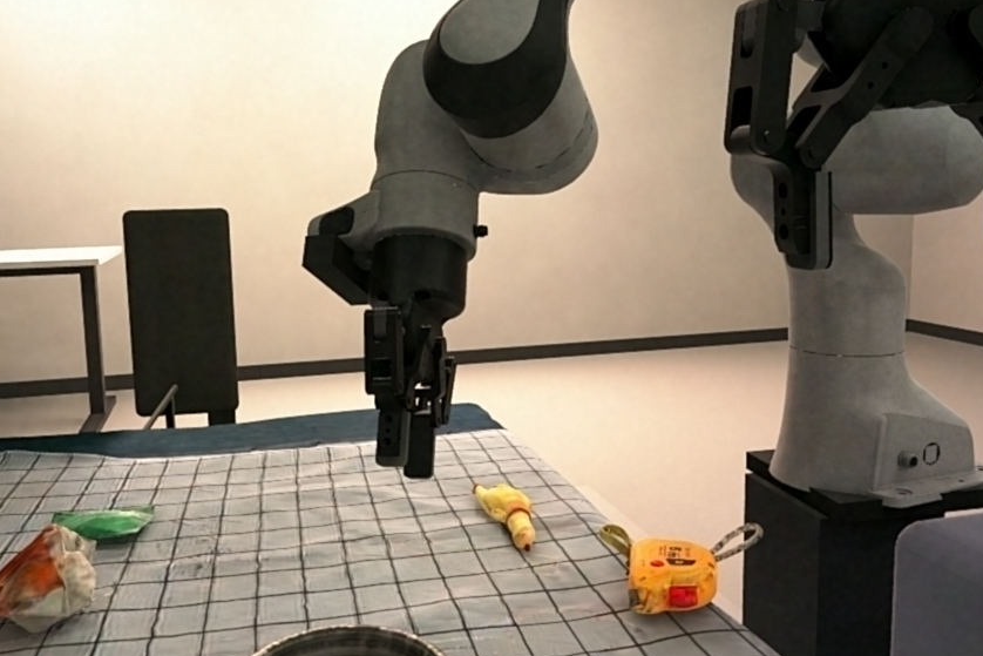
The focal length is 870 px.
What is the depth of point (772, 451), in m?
0.995
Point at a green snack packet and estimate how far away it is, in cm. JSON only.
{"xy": [94, 523], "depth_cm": 82.5}
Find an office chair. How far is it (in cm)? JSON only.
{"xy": [196, 344], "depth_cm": 187.5}
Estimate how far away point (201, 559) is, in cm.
77.8
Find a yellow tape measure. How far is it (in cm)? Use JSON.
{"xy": [691, 566], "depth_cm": 66.0}
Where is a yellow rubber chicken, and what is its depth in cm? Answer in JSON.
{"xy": [510, 500], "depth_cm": 83.9}
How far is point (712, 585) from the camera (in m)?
0.662
